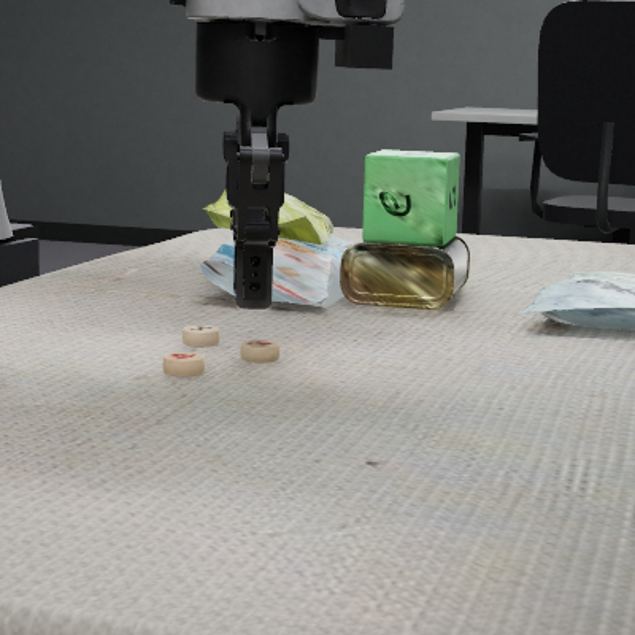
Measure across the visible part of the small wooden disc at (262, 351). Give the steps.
Real size: about 2.5 cm
Edges: (239, 351), (279, 351)
Size in the image = 279 - 239 = 40 px
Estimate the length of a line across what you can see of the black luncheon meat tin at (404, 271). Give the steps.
Real size: about 5.0 cm
Edges: (403, 244), (407, 307)
Size in the image = sqrt((407 - 403)^2 + (307 - 244)^2) = 63 px
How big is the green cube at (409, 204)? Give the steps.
Real size: about 7.6 cm
Edges: (408, 244), (412, 150)
Size in the image = sqrt((412 - 408)^2 + (244 - 150)^2) = 94 px
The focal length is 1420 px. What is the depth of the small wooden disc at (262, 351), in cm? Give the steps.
Depth = focal length * real size / size in the image = 1420 * 2.5 / 40 = 88.8 cm
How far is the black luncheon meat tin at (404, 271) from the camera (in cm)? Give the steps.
Depth = focal length * real size / size in the image = 1420 * 5.0 / 63 = 112.7 cm
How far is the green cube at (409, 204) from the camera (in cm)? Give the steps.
Depth = focal length * real size / size in the image = 1420 * 7.6 / 94 = 114.8 cm
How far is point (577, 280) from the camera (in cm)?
109.1
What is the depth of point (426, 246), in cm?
110.6
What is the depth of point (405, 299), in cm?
111.7
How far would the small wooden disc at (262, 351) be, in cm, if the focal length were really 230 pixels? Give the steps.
Depth = focal length * real size / size in the image = 230 * 2.5 / 40 = 14.4 cm
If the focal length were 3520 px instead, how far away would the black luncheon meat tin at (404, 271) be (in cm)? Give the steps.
Depth = focal length * real size / size in the image = 3520 * 5.0 / 63 = 279.4 cm
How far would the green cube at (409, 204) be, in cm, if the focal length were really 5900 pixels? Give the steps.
Depth = focal length * real size / size in the image = 5900 * 7.6 / 94 = 477.0 cm
